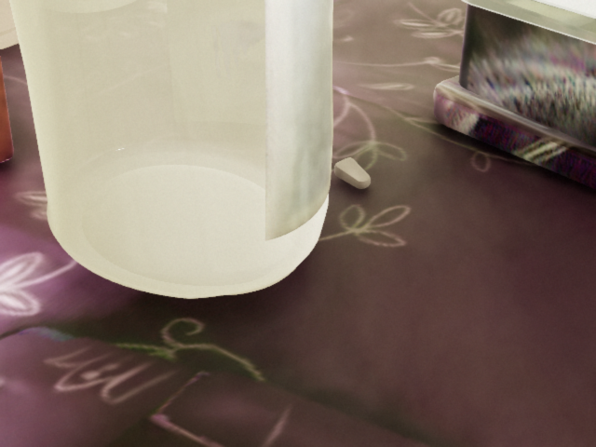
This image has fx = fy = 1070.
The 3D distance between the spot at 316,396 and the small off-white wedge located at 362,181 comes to 3.7 inches.
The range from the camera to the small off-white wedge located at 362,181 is 12.3 inches.
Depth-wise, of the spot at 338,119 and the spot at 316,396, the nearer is the spot at 316,396.
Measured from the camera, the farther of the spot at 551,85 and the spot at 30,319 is the spot at 551,85.
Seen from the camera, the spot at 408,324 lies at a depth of 10.3 inches.
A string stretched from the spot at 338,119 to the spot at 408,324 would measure 4.4 inches.
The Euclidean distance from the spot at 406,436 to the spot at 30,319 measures 3.9 inches.
